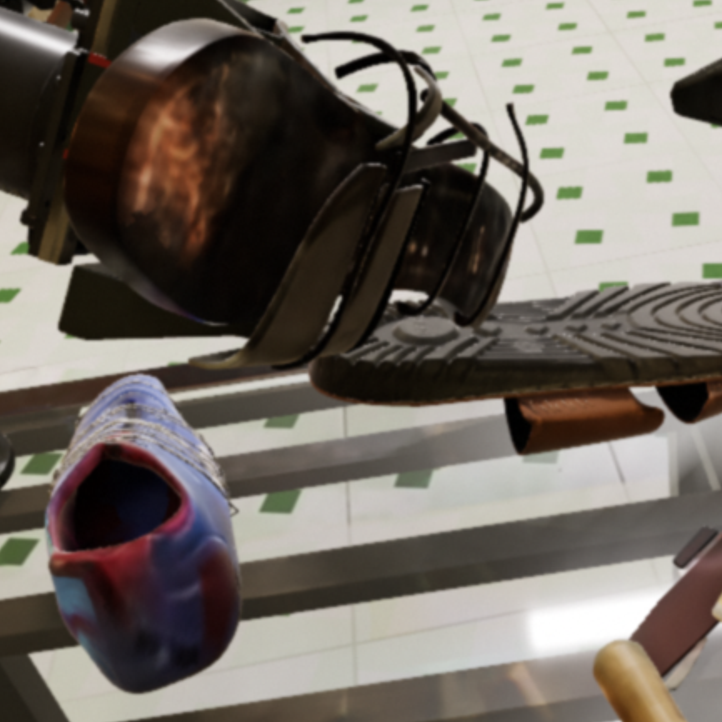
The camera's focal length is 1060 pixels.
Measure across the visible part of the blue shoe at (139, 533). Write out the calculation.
Physical size ≈ 8.3 cm
Edge pixels: (46, 538), (233, 529)
Size in pixels = sqrt((233 - 46)^2 + (538 - 529)^2) = 187 px
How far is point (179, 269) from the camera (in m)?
0.234
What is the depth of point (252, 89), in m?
0.241
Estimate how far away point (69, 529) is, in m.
0.501
